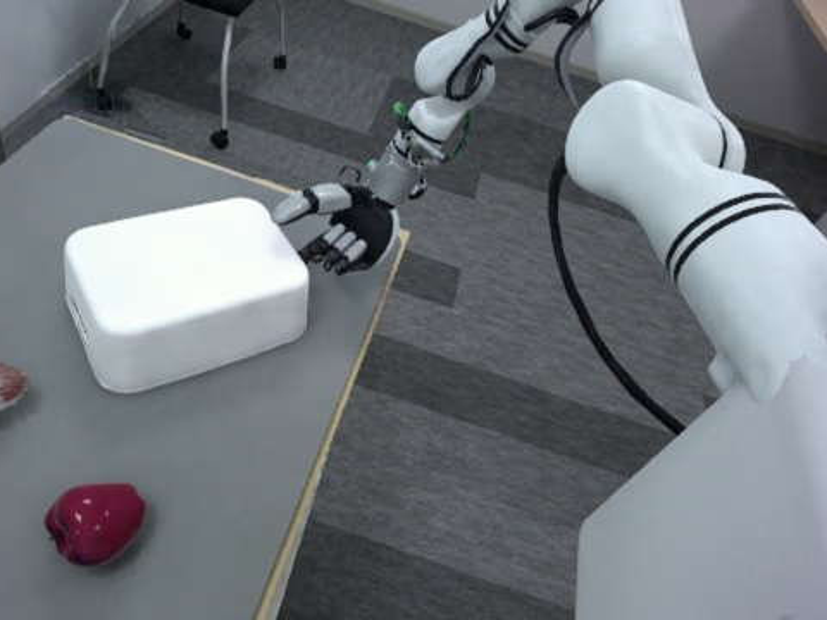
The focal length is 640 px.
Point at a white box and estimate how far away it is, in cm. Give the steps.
Position in the image: (231, 267)
Edges: (164, 212), (212, 368)
Size in the image = sqrt((212 - 164)**2 + (368 - 212)**2) = 163 px
True size ~ 21.1 cm
Depth = focal length * true size / size in the image = 640 * 21.1 / 163 = 82.8 cm
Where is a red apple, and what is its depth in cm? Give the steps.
Position in the image: (104, 514)
Edges: (67, 490), (125, 549)
Size in the image = sqrt((125 - 67)**2 + (549 - 490)**2) = 83 px
True size ~ 7.7 cm
Depth = focal length * true size / size in the image = 640 * 7.7 / 83 = 59.4 cm
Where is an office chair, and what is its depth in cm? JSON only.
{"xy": [240, 6], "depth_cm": 219.0}
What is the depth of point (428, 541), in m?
1.541
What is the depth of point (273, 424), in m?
0.761
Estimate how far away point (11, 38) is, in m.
2.091
